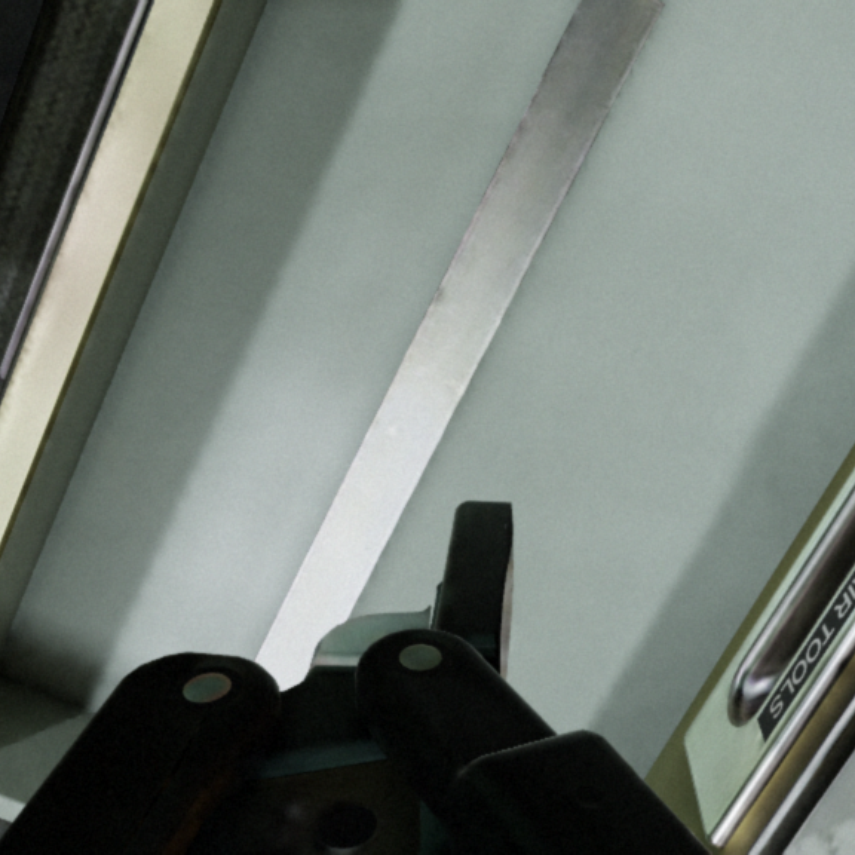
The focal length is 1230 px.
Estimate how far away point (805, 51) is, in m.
0.416
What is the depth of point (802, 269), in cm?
44.3
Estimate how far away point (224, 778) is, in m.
0.101
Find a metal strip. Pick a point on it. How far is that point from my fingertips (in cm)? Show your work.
Where the fingertips would meet: at (749, 555), depth ≈ 16.8 cm
Metal strip: at (593, 27), depth ≈ 40.9 cm
Ahead = object depth − fingertip depth = 40.9 − 16.8 = 24.1 cm
Right of the fingertips ≈ -1.3 cm
Down from the fingertips ≈ -15.0 cm
Straight-line distance = √(ahead² + right² + down²) = √(24.1² + (-1.3)² + (-15.0)²) = 28.4 cm
